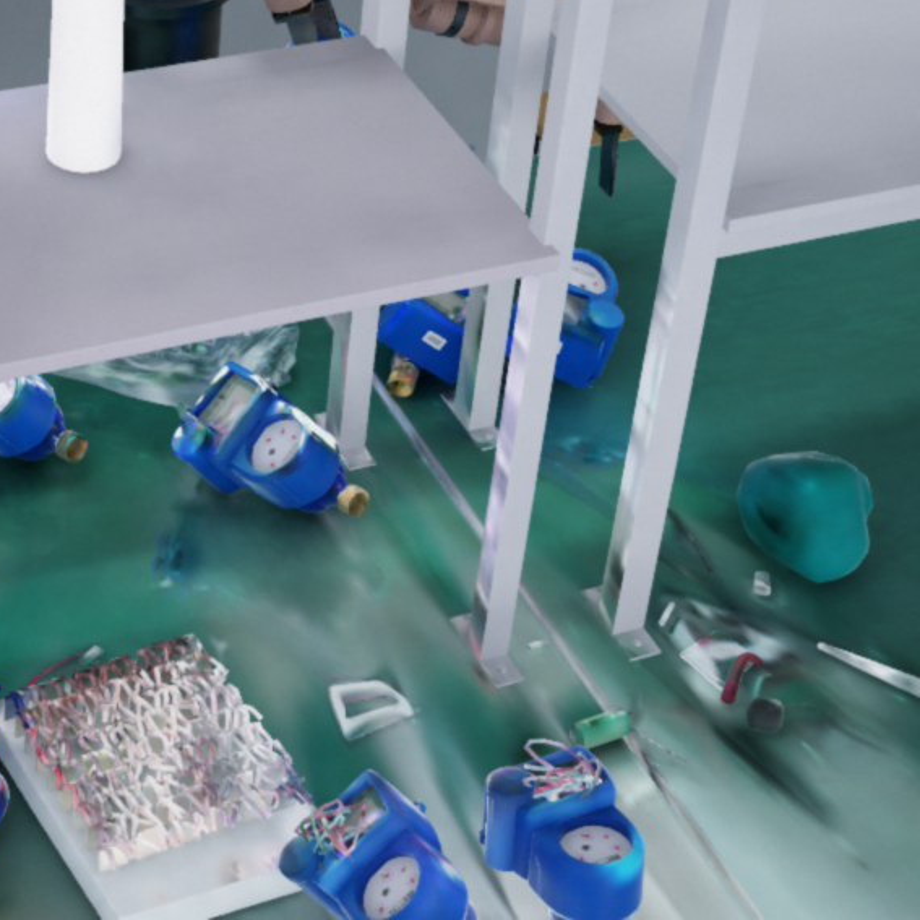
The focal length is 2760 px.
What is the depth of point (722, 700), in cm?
257.3
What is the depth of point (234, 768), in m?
2.384
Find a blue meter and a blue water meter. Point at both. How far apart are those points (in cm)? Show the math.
Blue meter: pixel (601, 857), depth ≈ 227.3 cm
Blue water meter: pixel (226, 451), depth ≈ 268.8 cm
Gap across the image ≈ 46.7 cm
Depth gap = 268.8 - 227.3 = 41.5 cm
Total distance = √(gap across the image² + depth gap²) = √(46.7² + 41.5²) = 62.5 cm
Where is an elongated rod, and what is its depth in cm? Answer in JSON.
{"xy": [889, 677], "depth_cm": 261.4}
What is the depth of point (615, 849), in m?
2.283
